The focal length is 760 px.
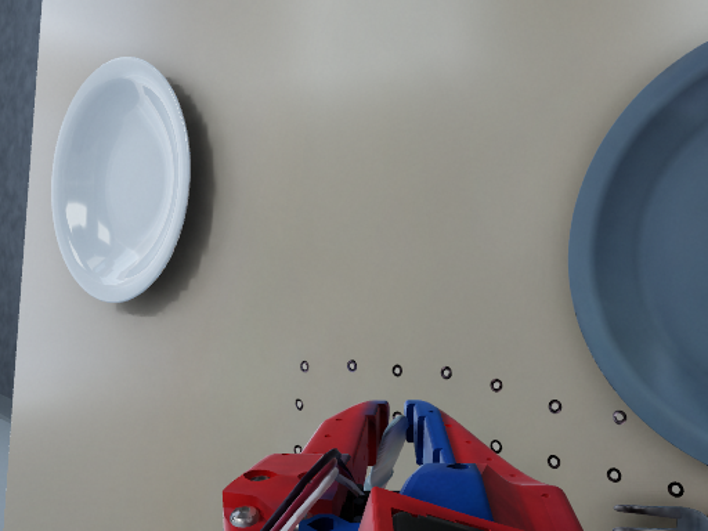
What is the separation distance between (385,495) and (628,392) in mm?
218

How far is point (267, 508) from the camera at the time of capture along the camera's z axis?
0.419 ft

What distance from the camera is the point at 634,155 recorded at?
0.304 m

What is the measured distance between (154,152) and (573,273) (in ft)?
1.070

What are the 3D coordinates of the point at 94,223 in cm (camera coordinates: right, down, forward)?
(-19.5, -3.2, 57.0)

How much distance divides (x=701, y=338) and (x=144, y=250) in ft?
1.208

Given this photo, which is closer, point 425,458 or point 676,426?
point 425,458

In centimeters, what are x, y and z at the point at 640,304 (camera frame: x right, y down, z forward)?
(11.6, 1.6, 30.7)

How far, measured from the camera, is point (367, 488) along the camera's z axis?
0.238 meters

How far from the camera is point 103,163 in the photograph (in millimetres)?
569

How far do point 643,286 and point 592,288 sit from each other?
21 millimetres

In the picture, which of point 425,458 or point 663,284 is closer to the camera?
point 425,458

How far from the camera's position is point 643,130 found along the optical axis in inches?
11.78

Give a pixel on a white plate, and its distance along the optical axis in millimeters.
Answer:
(126, 215), 550 millimeters

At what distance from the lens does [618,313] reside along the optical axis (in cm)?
30.7

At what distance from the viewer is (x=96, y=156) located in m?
0.571

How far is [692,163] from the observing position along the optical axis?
0.974ft

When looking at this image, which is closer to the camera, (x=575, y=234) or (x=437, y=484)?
(x=437, y=484)
